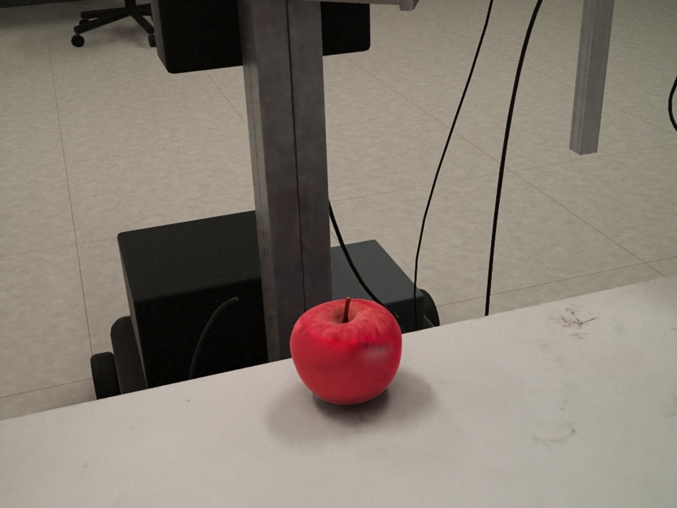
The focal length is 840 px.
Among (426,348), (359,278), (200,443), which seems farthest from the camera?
(359,278)

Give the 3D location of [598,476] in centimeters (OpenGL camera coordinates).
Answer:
(16.0, -13.6, -51.9)

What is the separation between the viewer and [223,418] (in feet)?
1.91

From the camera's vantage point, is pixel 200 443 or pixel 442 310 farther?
pixel 442 310

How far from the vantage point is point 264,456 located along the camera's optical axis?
21.43 inches

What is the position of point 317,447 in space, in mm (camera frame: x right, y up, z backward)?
(-14, -126, -551)

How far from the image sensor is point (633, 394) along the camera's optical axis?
0.59 m

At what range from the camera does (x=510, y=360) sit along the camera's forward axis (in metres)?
0.63

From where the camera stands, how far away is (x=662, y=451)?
1.762ft

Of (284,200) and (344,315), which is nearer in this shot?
(344,315)

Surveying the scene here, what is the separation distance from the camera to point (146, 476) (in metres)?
0.53

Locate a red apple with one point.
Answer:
(360, 337)

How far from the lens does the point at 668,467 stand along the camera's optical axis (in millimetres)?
523

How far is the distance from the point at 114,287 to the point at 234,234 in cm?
58.6

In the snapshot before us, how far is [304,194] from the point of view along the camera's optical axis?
1038 mm

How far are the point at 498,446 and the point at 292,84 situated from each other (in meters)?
0.56

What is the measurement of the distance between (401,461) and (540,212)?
1693 mm

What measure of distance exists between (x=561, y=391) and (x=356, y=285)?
828 mm
